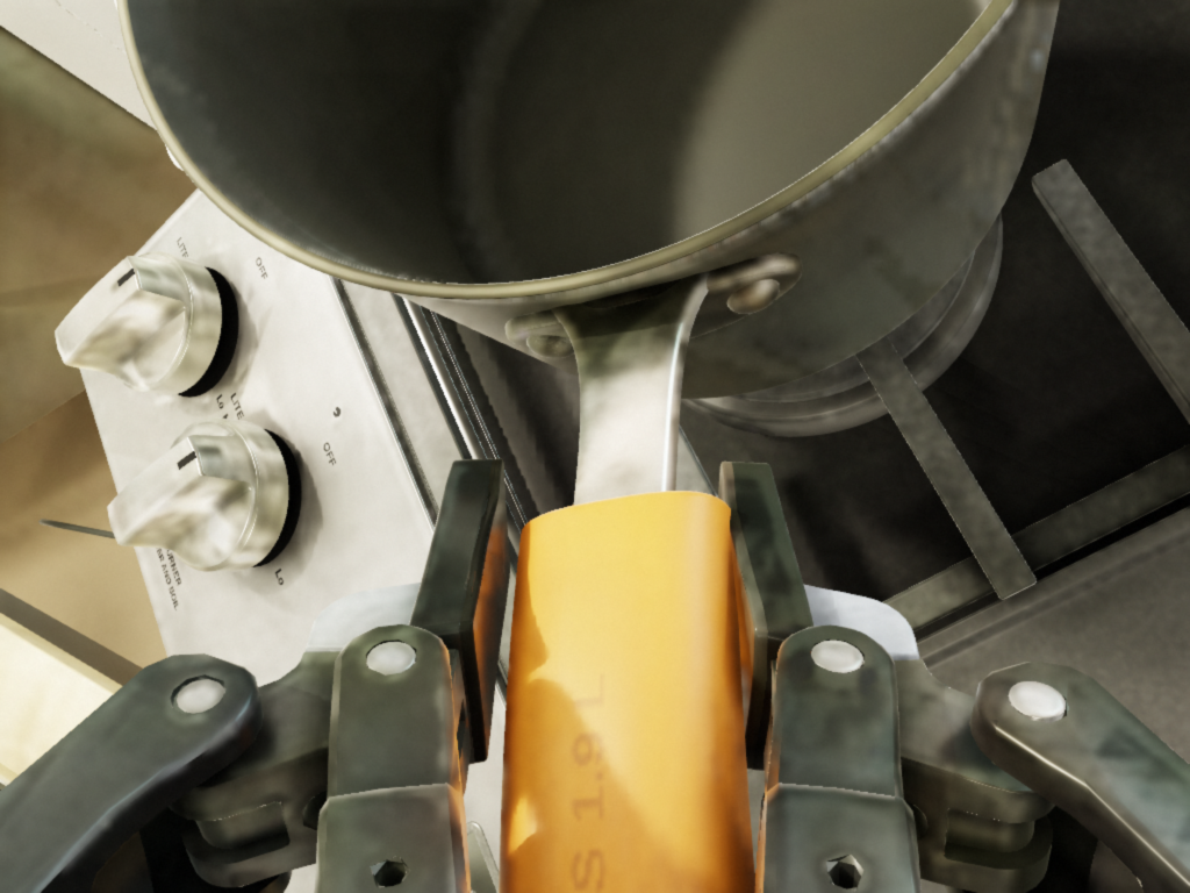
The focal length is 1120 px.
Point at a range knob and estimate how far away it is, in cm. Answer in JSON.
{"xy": [116, 322], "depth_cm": 37.9}
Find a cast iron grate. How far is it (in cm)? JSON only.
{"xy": [972, 579], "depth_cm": 29.6}
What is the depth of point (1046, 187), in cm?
28.4
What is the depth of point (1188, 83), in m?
0.329
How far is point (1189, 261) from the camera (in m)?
0.319
